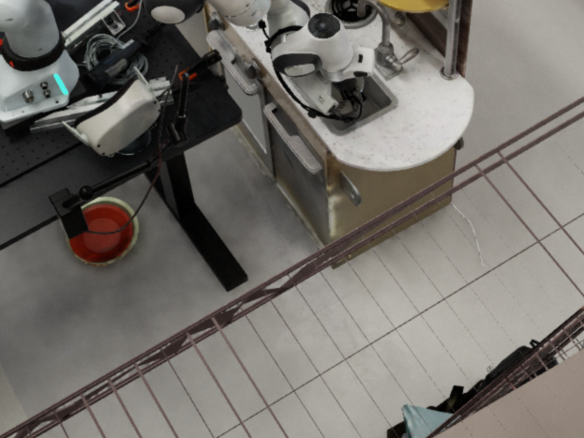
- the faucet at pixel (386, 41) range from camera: 10 ft.
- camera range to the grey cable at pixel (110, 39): 10 ft.
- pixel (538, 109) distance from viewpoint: 12 ft.
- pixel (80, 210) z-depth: 9 ft.
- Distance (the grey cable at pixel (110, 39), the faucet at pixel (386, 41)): 2 ft.
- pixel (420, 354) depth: 11 ft.
